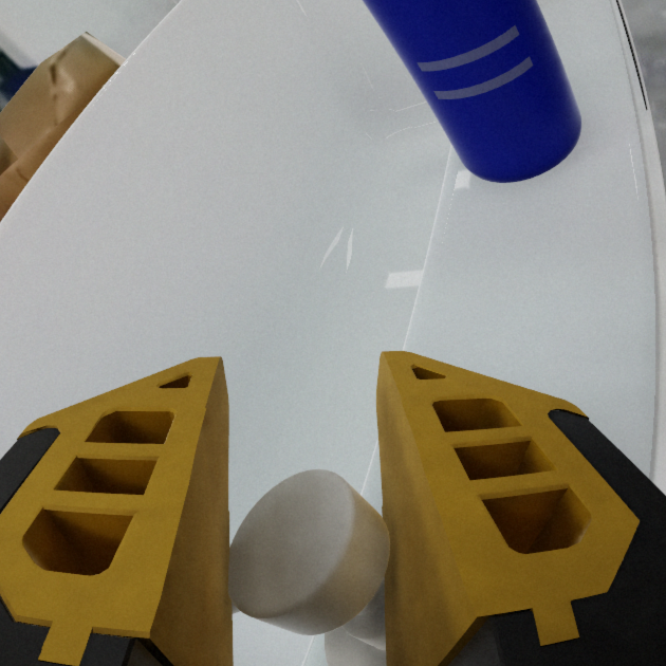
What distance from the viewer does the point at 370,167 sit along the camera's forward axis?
3.477 feet

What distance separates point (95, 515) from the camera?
51 mm

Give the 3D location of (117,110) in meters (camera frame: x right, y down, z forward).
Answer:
(-0.339, -0.352, 0.755)

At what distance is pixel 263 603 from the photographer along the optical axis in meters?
0.074

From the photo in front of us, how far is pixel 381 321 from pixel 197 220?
331mm

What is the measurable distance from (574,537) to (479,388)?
0.099ft

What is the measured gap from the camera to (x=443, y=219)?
16.4 cm

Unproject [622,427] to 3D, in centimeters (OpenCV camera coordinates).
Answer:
(6.0, 2.0, 10.1)

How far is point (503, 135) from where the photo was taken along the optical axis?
0.139 metres

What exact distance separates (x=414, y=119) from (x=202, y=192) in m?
0.499

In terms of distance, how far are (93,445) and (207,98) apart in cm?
93.1

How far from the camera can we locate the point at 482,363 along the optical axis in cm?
12.9

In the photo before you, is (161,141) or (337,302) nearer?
(161,141)

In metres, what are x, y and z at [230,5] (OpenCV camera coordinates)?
(-0.198, -0.663, 0.938)

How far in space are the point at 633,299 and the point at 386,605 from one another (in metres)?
0.086

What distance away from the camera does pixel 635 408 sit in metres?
0.101

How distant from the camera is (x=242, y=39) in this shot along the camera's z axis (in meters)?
0.942

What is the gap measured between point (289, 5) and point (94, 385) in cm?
89.5

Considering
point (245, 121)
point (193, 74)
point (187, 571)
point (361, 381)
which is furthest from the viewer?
point (245, 121)

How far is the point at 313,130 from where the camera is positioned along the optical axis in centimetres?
102.0

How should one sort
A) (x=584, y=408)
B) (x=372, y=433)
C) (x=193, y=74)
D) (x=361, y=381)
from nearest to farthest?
(x=584, y=408) → (x=372, y=433) → (x=361, y=381) → (x=193, y=74)

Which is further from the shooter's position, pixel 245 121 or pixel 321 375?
pixel 245 121

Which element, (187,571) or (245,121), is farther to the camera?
(245,121)
